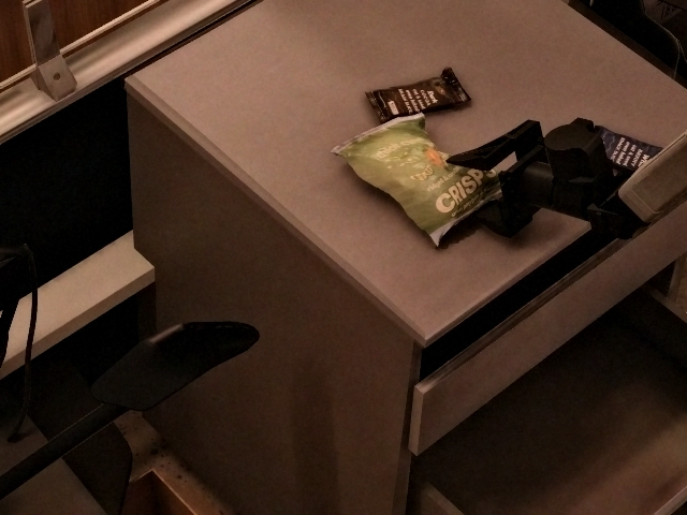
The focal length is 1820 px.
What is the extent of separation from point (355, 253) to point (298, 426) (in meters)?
0.423

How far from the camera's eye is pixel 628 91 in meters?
2.627

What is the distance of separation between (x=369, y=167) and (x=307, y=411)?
42.8 cm

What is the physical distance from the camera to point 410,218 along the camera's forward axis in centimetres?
245.5

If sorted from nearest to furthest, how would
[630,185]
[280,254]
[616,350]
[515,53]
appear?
[630,185] < [280,254] < [515,53] < [616,350]

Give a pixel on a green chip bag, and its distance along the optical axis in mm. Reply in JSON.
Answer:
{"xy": [393, 165], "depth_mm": 2441}

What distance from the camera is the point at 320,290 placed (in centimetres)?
247.3

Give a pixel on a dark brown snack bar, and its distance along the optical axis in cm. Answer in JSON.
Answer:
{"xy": [437, 99], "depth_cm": 258.4}

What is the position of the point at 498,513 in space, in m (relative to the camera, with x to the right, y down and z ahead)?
(0.231, 0.382, 2.721)

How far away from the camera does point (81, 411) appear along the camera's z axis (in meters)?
2.722

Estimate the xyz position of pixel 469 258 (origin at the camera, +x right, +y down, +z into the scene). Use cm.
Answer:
(16.7, 0.1, 241.2)

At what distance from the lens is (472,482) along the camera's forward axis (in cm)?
275.6

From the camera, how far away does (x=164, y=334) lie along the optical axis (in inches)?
95.02

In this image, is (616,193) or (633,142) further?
(633,142)

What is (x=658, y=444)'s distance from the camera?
2.811 m

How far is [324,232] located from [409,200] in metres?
0.121

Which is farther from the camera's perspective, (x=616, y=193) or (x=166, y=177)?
(x=166, y=177)

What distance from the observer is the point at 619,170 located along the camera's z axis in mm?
2518

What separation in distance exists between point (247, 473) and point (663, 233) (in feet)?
2.616
